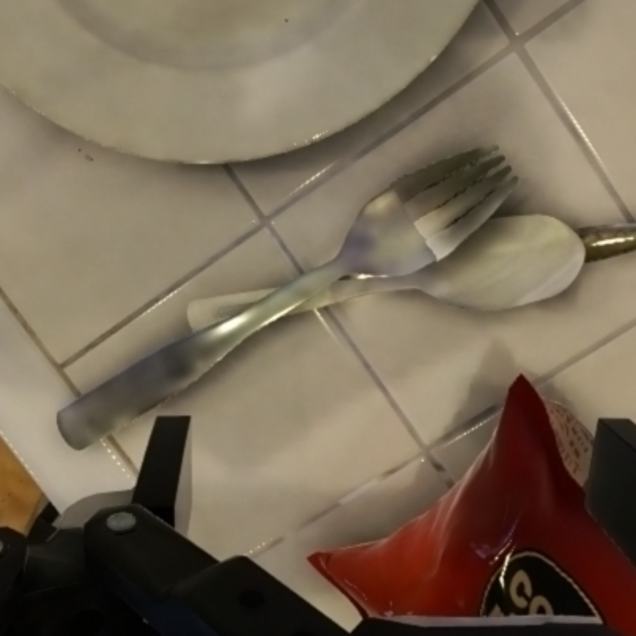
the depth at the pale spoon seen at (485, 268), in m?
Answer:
Looks like 0.282 meters.
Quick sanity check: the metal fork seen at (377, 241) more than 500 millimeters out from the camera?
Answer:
no
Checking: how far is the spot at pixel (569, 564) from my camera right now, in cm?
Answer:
24.4 centimeters, roughly.
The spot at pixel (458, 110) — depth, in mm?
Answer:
The spot at pixel (458, 110) sits about 275 millimeters away.
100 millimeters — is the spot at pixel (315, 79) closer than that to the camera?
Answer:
no
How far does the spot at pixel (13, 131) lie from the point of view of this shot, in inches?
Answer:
That's 10.9 inches.
